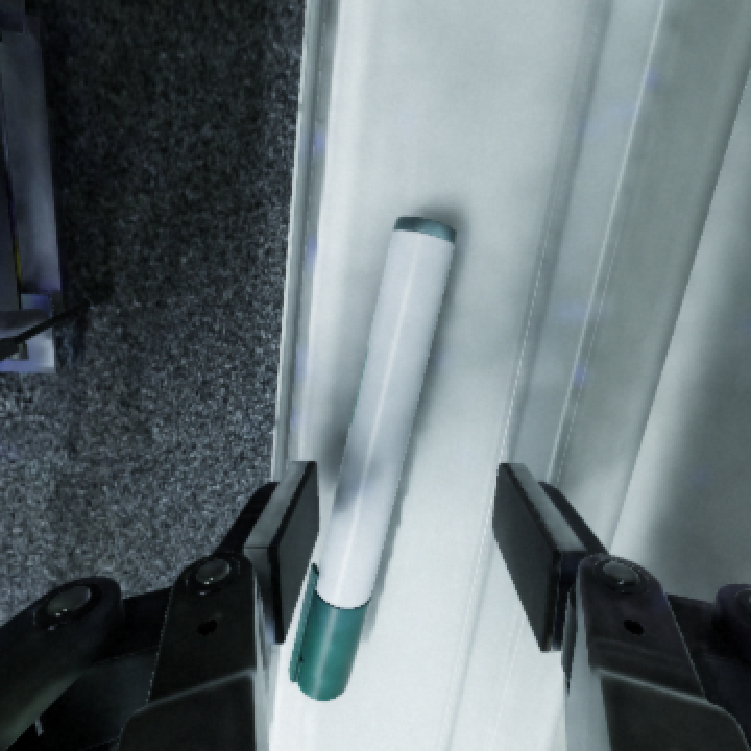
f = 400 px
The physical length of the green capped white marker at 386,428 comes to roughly 0.107 m.
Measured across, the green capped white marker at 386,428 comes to 0.016 m.
